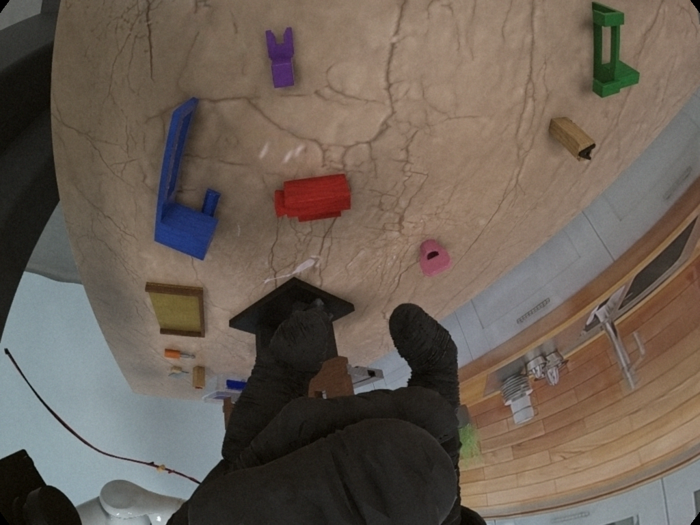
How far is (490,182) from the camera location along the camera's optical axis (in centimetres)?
31.2

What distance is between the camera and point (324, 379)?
12.00 inches

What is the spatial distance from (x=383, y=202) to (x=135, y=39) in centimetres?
28.0

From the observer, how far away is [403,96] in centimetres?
21.5

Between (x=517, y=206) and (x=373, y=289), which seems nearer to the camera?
(x=517, y=206)

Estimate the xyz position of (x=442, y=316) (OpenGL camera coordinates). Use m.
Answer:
(0.202, -0.118, -0.617)

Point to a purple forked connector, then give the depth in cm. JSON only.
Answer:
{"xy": [279, 70], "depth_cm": 16.3}

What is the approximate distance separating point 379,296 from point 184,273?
301 millimetres

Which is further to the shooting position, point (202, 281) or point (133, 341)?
point (133, 341)

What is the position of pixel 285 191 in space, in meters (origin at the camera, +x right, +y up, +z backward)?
(-0.058, 0.064, -0.257)

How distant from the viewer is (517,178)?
31.3 cm

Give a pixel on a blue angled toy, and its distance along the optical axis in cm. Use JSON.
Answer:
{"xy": [197, 231], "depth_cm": 24.9}

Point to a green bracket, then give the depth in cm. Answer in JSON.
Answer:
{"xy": [612, 78], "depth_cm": 16.9}

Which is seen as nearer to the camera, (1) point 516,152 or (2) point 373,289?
(1) point 516,152

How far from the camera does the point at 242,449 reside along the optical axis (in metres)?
0.07

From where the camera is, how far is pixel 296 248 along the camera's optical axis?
348 millimetres

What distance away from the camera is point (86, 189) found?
0.21 m

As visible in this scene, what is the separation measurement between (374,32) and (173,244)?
25.3 centimetres

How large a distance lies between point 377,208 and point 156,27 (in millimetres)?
273

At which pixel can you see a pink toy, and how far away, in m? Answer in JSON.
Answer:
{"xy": [439, 258], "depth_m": 0.367}

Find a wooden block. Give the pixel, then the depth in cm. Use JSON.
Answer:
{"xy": [572, 132], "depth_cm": 22.3}

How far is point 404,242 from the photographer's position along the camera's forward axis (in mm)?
377

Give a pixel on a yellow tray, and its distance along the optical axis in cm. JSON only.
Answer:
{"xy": [171, 300], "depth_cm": 37.8}
